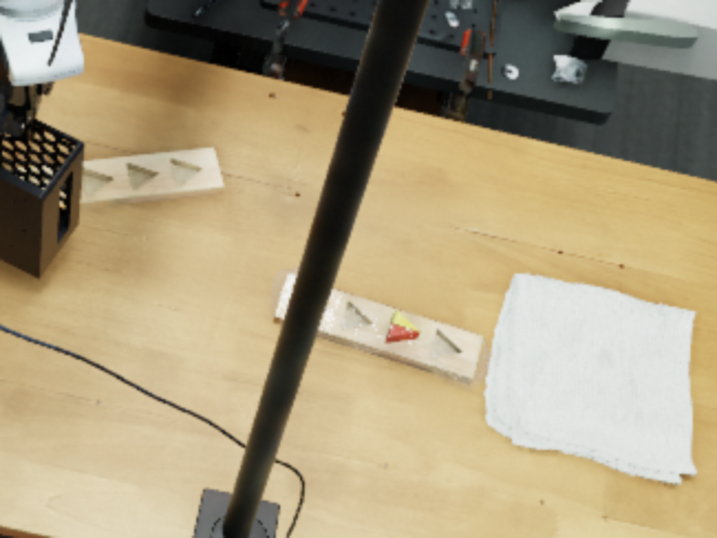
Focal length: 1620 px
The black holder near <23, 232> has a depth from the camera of 1.53 m.
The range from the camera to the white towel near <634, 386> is 1.70 m.
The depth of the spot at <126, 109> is 1.77 m.
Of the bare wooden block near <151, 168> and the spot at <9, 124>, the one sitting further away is the bare wooden block near <151, 168>.
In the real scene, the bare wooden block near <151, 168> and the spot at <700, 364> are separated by 0.62 m, point to point.
